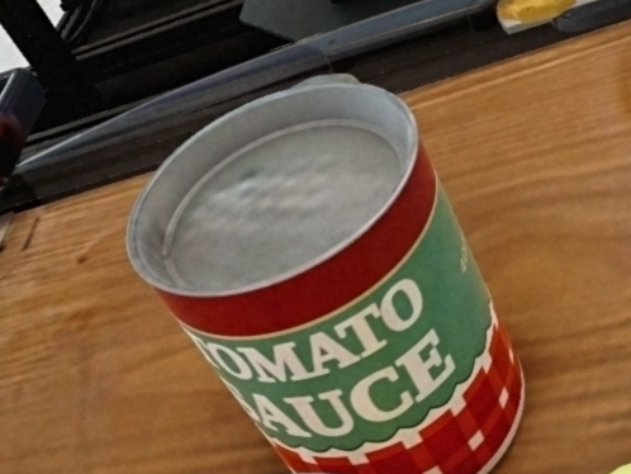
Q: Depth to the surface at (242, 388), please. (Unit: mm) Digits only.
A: 202
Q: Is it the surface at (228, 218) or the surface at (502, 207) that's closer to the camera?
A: surface at (228, 218)
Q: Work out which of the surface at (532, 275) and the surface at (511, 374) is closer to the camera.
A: surface at (511, 374)
